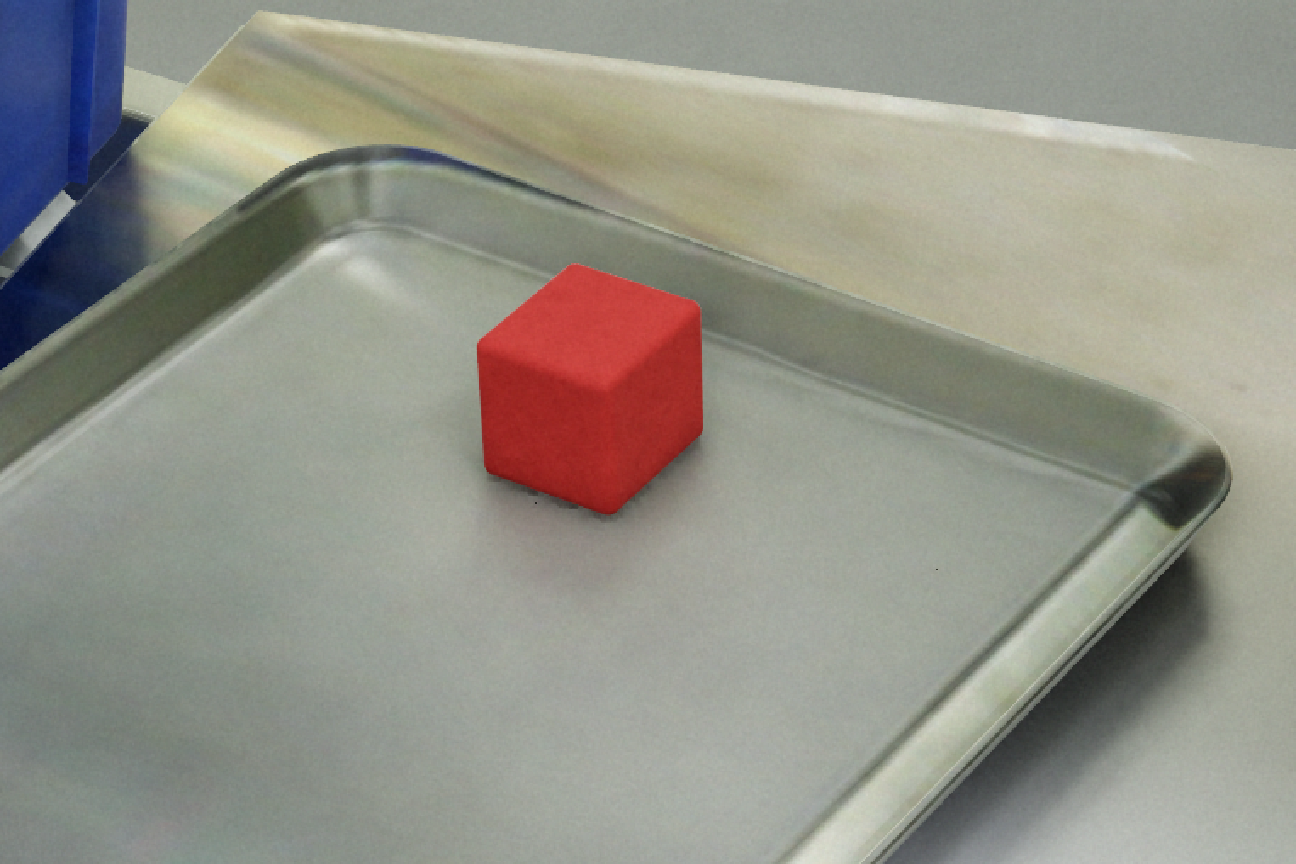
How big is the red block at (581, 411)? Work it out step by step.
Physical size ~ 5.2 cm
Endpoints: (553, 495), (626, 278)
Size in pixels = sqrt((626 - 553)**2 + (495 - 278)**2) = 229 px
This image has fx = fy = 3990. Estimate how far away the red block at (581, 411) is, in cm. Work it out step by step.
Distance from the camera = focal length * physical size / size in pixels = 3990 * 5.2 / 229 = 90.6 cm
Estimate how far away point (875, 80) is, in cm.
250.2
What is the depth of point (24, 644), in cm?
86.8
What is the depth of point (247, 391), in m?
0.941
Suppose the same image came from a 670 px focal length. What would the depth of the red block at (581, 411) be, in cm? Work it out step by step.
Distance from the camera = focal length * physical size / size in pixels = 670 * 5.2 / 229 = 15.2 cm
